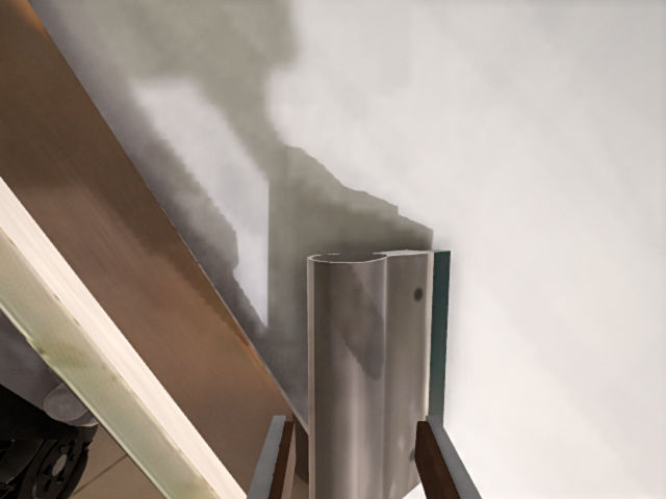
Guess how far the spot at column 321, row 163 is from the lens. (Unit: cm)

12.7 centimeters

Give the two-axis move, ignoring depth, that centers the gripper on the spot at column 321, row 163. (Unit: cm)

left by 1.3 centimeters, then up by 9.1 centimeters

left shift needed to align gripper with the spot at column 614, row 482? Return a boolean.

false

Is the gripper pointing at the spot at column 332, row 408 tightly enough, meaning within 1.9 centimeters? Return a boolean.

true

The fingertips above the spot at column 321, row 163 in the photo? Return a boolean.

false

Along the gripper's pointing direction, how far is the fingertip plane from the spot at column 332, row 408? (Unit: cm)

0.9 centimeters

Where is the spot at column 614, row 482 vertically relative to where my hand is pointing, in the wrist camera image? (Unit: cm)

down by 13.8 centimeters

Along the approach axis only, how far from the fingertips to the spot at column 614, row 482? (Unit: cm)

9.2 centimeters

